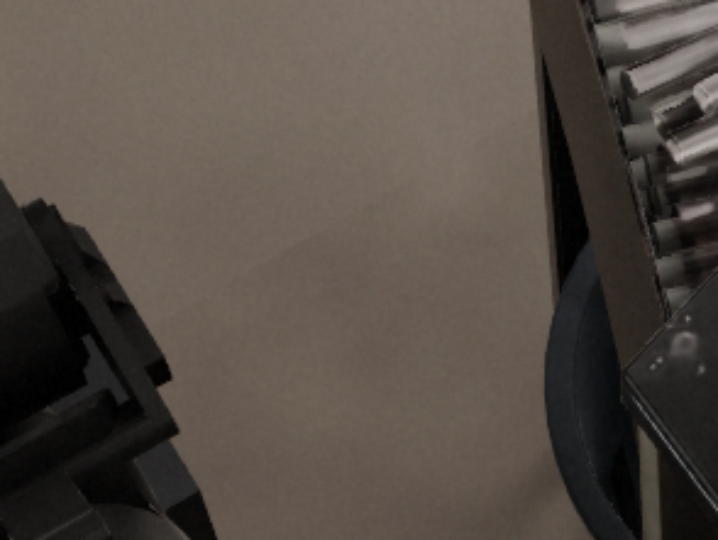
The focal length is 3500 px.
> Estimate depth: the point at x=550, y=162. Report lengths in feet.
5.9 feet
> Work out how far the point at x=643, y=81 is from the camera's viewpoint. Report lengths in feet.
4.3 feet
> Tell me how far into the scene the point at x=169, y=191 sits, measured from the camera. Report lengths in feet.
7.6 feet
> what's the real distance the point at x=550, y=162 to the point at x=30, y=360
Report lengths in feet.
3.2 feet
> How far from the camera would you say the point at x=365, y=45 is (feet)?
7.7 feet
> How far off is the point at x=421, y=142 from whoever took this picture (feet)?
7.6 feet
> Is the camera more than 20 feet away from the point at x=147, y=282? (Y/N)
N
